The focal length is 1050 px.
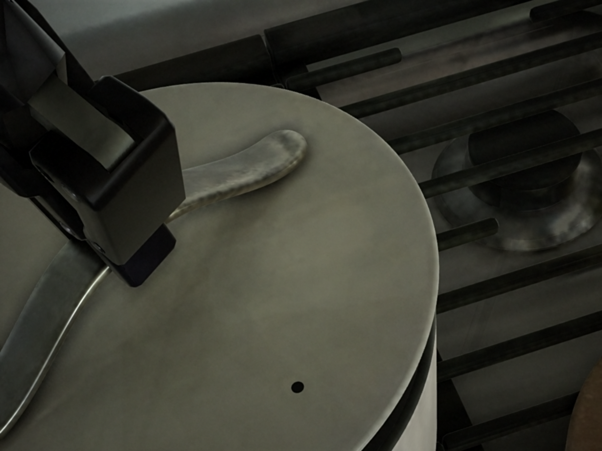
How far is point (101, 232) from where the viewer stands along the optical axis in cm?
25.3

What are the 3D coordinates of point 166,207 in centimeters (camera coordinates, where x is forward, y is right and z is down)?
(27.7, -3.6, -0.5)

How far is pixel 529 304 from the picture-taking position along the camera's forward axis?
0.562 metres

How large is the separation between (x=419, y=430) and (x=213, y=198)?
0.104m

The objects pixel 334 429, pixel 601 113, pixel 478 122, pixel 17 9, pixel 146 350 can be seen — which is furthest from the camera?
pixel 601 113

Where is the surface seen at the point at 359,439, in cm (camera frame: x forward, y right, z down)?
(30.5, 1.7, 6.2)

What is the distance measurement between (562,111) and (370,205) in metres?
0.327

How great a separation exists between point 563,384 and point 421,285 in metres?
0.223

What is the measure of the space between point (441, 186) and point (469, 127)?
46 millimetres

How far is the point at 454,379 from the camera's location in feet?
1.763

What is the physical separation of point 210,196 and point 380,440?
15.4cm

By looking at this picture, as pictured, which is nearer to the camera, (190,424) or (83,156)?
(83,156)

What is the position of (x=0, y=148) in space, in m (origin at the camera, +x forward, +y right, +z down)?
(0.264, -0.076, -0.019)

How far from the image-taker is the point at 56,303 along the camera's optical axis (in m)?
0.331

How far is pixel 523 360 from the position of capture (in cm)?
54.0

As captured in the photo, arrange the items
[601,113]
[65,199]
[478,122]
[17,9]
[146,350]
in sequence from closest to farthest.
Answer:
[17,9]
[65,199]
[146,350]
[478,122]
[601,113]

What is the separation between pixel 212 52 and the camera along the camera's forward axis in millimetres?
631

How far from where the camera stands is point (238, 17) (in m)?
0.690

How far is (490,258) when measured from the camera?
1.917 feet

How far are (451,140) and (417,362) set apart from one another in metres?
0.344

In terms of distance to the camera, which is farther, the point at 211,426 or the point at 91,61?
the point at 91,61

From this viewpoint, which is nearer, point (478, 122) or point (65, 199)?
point (65, 199)

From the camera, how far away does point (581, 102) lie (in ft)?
2.143
